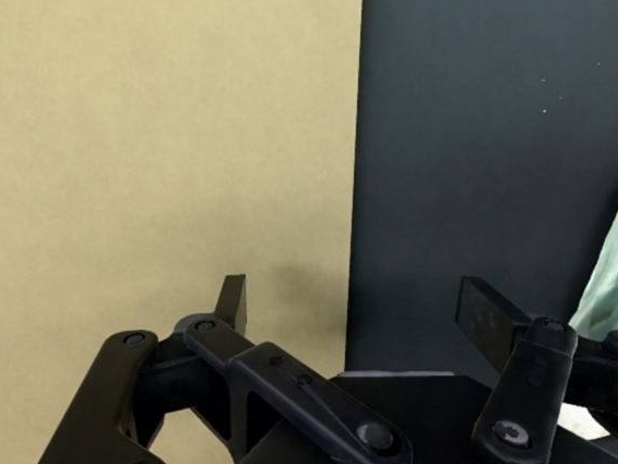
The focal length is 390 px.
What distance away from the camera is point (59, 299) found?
0.183 meters

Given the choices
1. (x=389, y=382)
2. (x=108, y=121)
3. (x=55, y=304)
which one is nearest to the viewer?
(x=389, y=382)

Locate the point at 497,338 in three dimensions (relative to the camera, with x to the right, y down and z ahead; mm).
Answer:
(63, 36, 134)

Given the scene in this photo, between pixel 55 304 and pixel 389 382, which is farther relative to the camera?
pixel 55 304

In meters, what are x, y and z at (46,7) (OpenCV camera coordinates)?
(-0.104, -0.089, 0.149)

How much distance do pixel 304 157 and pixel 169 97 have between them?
0.201 ft

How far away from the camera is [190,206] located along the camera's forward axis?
0.173 meters

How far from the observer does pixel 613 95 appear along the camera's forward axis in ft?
0.582

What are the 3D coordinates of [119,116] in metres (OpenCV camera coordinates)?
(-0.080, -0.049, 0.162)

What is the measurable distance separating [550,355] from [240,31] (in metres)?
0.151

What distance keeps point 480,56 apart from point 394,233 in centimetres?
8.4

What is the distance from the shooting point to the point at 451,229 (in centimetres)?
18.9

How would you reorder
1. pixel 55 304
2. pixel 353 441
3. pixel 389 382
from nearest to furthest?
pixel 353 441 < pixel 389 382 < pixel 55 304

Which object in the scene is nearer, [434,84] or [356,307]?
[434,84]

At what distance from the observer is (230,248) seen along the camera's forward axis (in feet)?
0.590

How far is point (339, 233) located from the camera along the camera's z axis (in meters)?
0.180

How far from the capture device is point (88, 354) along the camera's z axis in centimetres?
19.2

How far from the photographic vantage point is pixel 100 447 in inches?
2.72

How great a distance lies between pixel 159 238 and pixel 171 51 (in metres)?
0.080

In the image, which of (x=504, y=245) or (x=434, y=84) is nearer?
(x=434, y=84)

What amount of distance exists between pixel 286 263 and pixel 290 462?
115mm

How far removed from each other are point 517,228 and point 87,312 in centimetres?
21.0

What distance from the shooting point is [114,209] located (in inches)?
6.79
